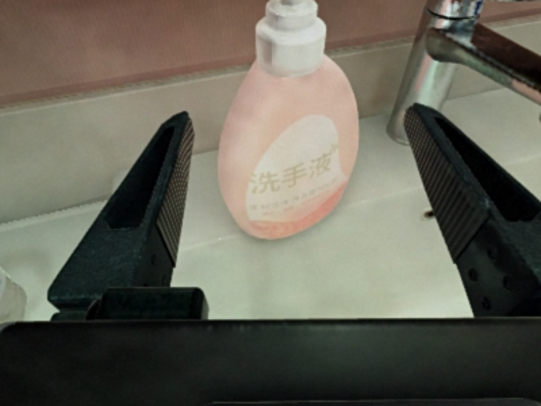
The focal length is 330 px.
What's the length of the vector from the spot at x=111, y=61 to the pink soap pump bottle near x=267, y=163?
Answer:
approx. 0.176 metres
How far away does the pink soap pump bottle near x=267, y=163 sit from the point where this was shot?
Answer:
approx. 0.193 metres
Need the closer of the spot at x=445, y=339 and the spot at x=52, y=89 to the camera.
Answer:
the spot at x=445, y=339
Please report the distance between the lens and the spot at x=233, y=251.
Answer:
approx. 0.272 metres
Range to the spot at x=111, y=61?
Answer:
approx. 0.261 metres
